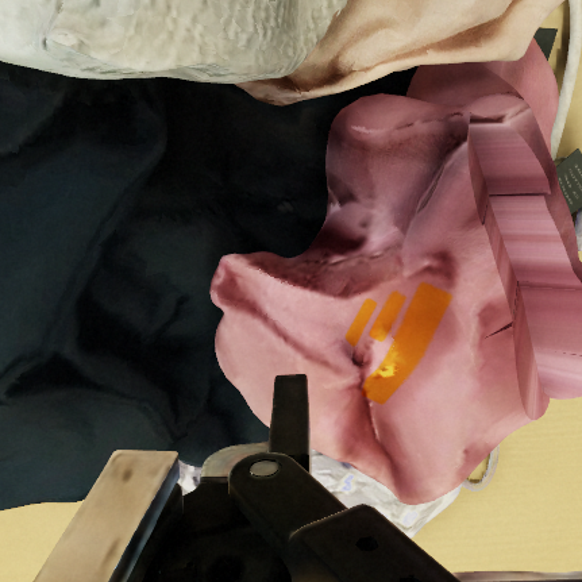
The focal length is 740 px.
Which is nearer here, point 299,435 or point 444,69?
point 299,435

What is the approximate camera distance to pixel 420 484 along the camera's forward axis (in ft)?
0.94

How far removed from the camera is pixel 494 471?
0.40m

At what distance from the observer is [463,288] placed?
0.25 metres

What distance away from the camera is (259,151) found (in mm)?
306

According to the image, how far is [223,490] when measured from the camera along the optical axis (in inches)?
4.85

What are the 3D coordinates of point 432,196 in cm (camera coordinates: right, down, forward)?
(4.8, -3.2, 24.8)

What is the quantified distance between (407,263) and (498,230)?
0.128 ft

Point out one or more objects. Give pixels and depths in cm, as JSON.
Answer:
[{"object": "pink shirt", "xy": [381, 305], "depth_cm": 25.7}, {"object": "white cord", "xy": [575, 20], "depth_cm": 31.9}]

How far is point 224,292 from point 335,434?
6.7 cm

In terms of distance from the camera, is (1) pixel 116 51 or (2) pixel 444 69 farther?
(2) pixel 444 69

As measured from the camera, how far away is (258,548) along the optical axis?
116 millimetres

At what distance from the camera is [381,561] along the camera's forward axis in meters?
0.09

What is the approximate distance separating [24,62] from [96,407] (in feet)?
0.41

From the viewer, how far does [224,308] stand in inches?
10.36

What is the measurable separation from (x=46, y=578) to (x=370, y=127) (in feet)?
0.69

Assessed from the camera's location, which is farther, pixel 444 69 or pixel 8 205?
pixel 444 69

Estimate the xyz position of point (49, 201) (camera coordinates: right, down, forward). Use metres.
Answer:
(-0.082, -0.030, 0.255)
